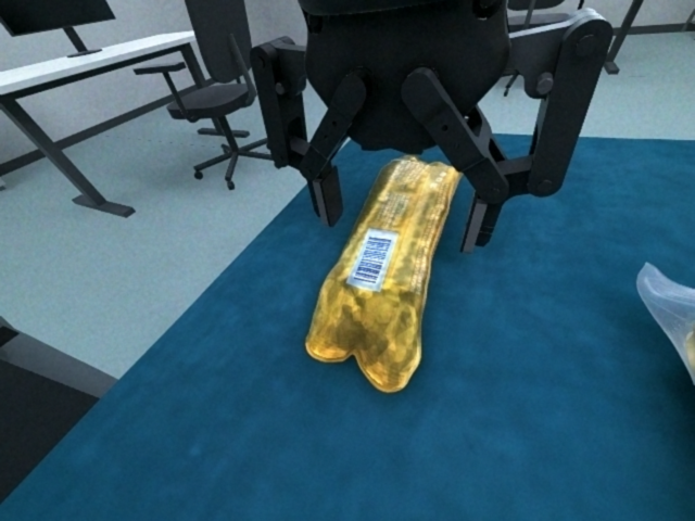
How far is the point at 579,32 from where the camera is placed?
0.262 ft

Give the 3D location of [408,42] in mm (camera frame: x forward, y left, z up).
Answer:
(99, -23, 80)

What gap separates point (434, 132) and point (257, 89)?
91mm

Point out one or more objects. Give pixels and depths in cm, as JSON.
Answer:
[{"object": "golden snack packet", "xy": [373, 321], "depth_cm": 14.0}]

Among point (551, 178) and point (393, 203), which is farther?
point (393, 203)

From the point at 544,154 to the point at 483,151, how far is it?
2.2 centimetres

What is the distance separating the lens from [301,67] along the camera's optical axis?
0.415ft

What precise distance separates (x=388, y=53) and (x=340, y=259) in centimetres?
10.0

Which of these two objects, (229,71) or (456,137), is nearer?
(456,137)

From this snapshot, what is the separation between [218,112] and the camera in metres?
1.506

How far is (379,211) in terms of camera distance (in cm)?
18.9

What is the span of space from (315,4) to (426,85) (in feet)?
0.147

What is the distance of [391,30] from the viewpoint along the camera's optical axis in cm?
9.8

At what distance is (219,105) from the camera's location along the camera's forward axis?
1490 mm

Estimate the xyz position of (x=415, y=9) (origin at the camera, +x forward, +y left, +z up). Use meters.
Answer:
(0.090, -0.023, 0.085)

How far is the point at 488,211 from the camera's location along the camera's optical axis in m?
0.137

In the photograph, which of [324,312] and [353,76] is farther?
[324,312]

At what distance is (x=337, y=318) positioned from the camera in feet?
0.475
